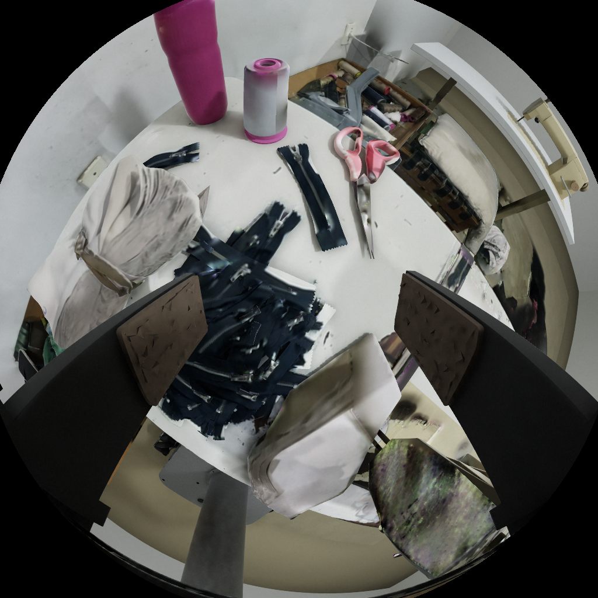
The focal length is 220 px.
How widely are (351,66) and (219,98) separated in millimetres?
834

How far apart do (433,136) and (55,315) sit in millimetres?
955

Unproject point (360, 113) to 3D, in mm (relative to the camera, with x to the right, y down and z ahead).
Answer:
(201, -610, 526)

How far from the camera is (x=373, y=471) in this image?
0.535 ft

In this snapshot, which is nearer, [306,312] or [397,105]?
[306,312]

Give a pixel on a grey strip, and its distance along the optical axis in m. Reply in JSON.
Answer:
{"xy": [357, 111], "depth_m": 0.526}

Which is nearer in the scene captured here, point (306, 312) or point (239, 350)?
point (239, 350)

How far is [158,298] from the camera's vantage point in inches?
2.21

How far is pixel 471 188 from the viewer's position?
0.52 m

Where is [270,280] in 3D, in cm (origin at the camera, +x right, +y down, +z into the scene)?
(-3.0, -2.0, 22.6)

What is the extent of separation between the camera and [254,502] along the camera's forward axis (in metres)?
0.64

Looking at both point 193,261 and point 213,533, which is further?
point 213,533

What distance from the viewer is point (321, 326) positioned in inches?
9.64

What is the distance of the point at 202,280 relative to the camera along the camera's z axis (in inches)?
8.72

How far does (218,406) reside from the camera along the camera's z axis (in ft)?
0.69

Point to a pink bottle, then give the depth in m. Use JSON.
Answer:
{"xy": [209, 100], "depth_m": 0.193}

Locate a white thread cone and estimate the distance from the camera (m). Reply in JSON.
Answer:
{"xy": [262, 114], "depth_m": 0.198}

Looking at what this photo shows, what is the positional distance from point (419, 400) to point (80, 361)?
0.35 metres

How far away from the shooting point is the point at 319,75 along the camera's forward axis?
54.1 cm

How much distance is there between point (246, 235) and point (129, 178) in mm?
140
